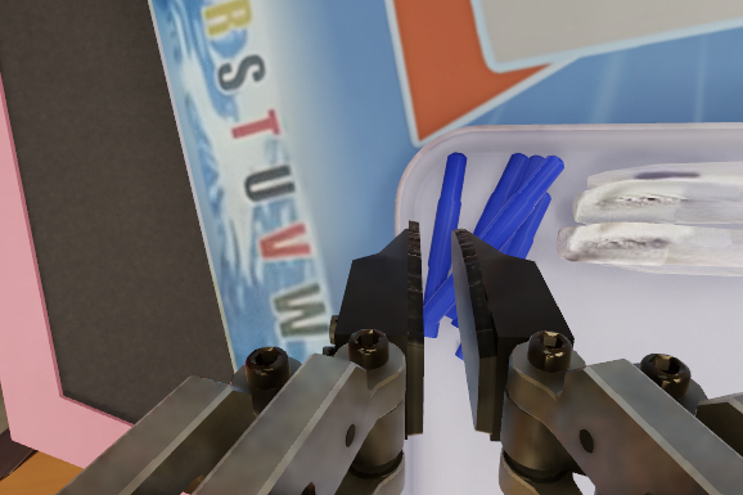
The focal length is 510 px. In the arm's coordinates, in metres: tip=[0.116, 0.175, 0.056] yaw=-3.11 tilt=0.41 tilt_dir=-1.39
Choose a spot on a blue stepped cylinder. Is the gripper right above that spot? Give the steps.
Blue stepped cylinder: at (539, 183)
Where the gripper would land: (435, 237)
Gap right in the image ≈ 0.030 m
Gap up in the image ≈ 0.016 m
Image right, in the arm's axes = (cos(yaw), sin(yaw)) = (cos(-3.11), sin(-3.11)) = (-1.000, -0.032)
Image up, in the arm's axes = (-sin(yaw), cos(yaw)) = (0.032, -1.000)
Move = gap right × image right + gap up × image up = 0.030 × (-1.000, -0.032) + 0.016 × (0.032, -1.000) = (-0.029, -0.017) m
New position = tip + move = (0.116, 0.175) + (-0.029, -0.017) = (0.087, 0.158) m
Length of the move = √((-0.029)² + (-0.017)²) = 0.034 m
Lined up (within 0.02 m)? 0.034 ≥ 0.02, so no
